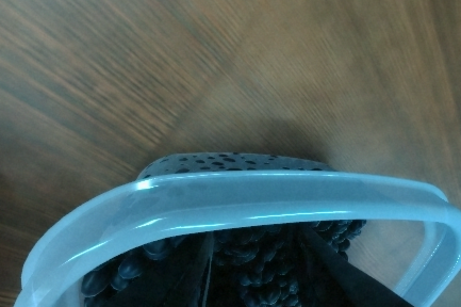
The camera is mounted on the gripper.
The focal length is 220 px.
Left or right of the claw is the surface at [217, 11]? Left
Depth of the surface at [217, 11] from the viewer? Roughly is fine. About 9cm
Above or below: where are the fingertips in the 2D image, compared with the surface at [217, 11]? Below
